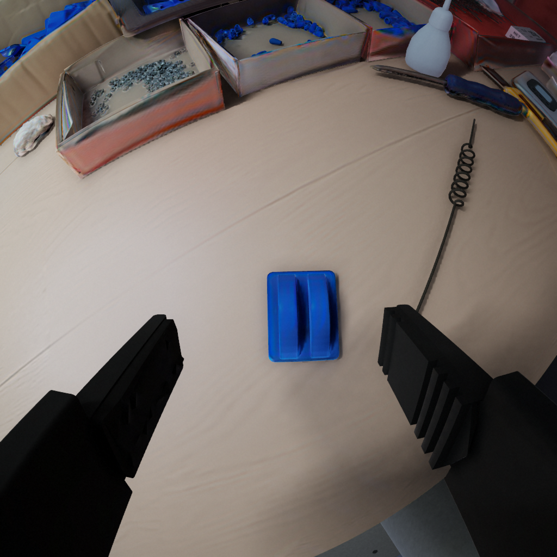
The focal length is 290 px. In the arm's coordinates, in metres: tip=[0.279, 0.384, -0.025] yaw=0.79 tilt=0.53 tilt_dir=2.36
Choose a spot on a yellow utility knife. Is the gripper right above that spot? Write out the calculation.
Yellow utility knife: at (549, 135)
Where the gripper would land: (282, 341)
Error right in the image: about 0.266 m
Error up in the image: about 0.161 m
Image right, in the arm's axes = (cos(yaw), sin(yaw)) = (cos(0.79), sin(0.79)) = (0.704, 0.710)
Image up, in the arm's axes = (-sin(yaw), cos(yaw)) = (-0.710, 0.704)
Move = error right * image right + error up * image up = 0.266 * (0.704, 0.710) + 0.161 * (-0.710, 0.704) = (0.073, 0.302) m
Target = tip + move = (0.279, 0.384) + (0.073, 0.302) = (0.352, 0.686) m
Length of the move = sqrt(0.073^2 + 0.302^2) = 0.311 m
Lined up (within 0.02 m)? 0.311 >= 0.02, so no
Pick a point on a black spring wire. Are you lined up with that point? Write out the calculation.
Black spring wire: at (467, 157)
Where the gripper would land: (282, 341)
Error right in the image: about 0.129 m
Error up in the image: about 0.108 m
Image right, in the arm's axes = (cos(yaw), sin(yaw)) = (cos(0.79), sin(0.79)) = (0.704, 0.710)
Image up, in the arm's axes = (-sin(yaw), cos(yaw)) = (-0.710, 0.704)
Move = error right * image right + error up * image up = 0.129 * (0.704, 0.710) + 0.108 * (-0.710, 0.704) = (0.014, 0.168) m
Target = tip + move = (0.279, 0.384) + (0.014, 0.168) = (0.293, 0.552) m
Length of the move = sqrt(0.014^2 + 0.168^2) = 0.169 m
Lined up (within 0.02 m)? 0.169 >= 0.02, so no
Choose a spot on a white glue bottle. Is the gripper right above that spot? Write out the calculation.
White glue bottle: at (435, 45)
Where the gripper would land: (282, 341)
Error right in the image: about 0.132 m
Error up in the image: about 0.209 m
Image right, in the arm's axes = (cos(yaw), sin(yaw)) = (cos(0.79), sin(0.79)) = (0.704, 0.710)
Image up, in the arm's axes = (-sin(yaw), cos(yaw)) = (-0.710, 0.704)
Move = error right * image right + error up * image up = 0.132 * (0.704, 0.710) + 0.209 * (-0.710, 0.704) = (-0.055, 0.241) m
Target = tip + move = (0.279, 0.384) + (-0.055, 0.241) = (0.224, 0.625) m
Length of the move = sqrt((-0.055)^2 + 0.241^2) = 0.247 m
Lined up (within 0.02 m)? 0.247 >= 0.02, so no
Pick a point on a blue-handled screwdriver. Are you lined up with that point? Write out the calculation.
Blue-handled screwdriver: at (459, 90)
Where the gripper would land: (282, 341)
Error right in the image: about 0.153 m
Error up in the image: about 0.181 m
Image right, in the arm's axes = (cos(yaw), sin(yaw)) = (cos(0.79), sin(0.79)) = (0.704, 0.710)
Image up, in the arm's axes = (-sin(yaw), cos(yaw)) = (-0.710, 0.704)
Move = error right * image right + error up * image up = 0.153 * (0.704, 0.710) + 0.181 * (-0.710, 0.704) = (-0.021, 0.236) m
Target = tip + move = (0.279, 0.384) + (-0.021, 0.236) = (0.258, 0.620) m
Length of the move = sqrt((-0.021)^2 + 0.236^2) = 0.237 m
Lined up (within 0.02 m)? 0.237 >= 0.02, so no
